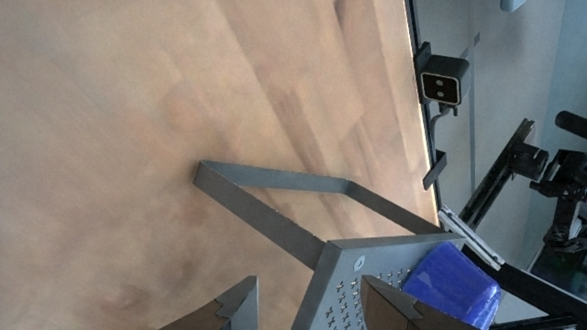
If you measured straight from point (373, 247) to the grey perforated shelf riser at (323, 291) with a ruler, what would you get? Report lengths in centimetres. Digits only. 4
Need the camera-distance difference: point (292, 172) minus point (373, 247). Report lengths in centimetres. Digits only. 14
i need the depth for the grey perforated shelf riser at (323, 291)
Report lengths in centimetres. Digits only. 22
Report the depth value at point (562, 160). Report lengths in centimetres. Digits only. 86
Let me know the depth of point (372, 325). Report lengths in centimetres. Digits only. 16
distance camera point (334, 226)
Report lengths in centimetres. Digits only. 49
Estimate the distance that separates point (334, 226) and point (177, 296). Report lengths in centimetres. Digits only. 20
